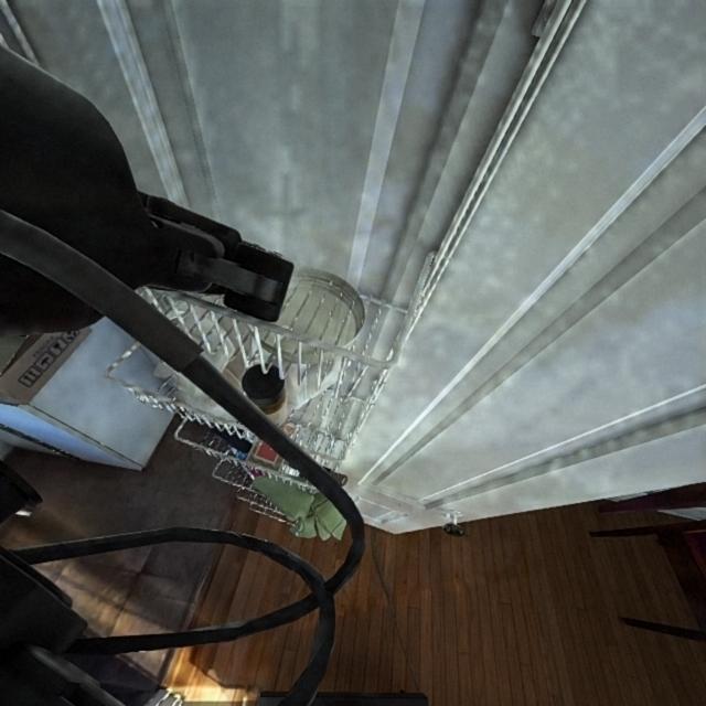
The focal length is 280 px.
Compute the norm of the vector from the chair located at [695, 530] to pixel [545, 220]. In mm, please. 1877
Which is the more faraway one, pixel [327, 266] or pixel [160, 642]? pixel [327, 266]
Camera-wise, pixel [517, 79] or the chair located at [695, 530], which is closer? pixel [517, 79]
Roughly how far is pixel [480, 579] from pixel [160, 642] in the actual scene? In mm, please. 1779
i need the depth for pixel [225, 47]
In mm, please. 160
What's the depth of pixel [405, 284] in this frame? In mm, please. 244
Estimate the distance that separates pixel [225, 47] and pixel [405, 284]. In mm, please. 187
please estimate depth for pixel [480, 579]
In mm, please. 1367
